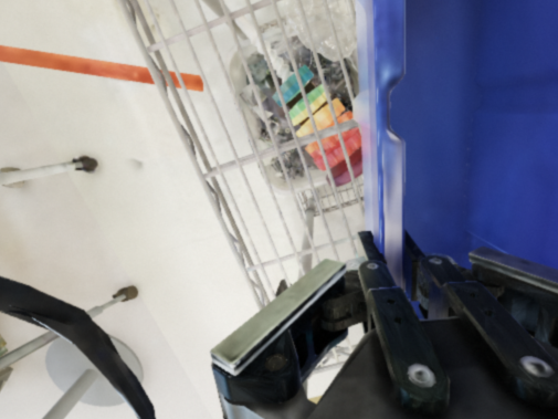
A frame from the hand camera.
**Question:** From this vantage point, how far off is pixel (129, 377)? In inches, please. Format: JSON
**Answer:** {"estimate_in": 3.3}

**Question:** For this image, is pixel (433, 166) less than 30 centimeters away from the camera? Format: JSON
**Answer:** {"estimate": true}

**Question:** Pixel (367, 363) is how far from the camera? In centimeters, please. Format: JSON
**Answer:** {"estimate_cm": 7.7}

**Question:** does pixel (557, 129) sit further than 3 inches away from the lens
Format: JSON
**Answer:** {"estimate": true}

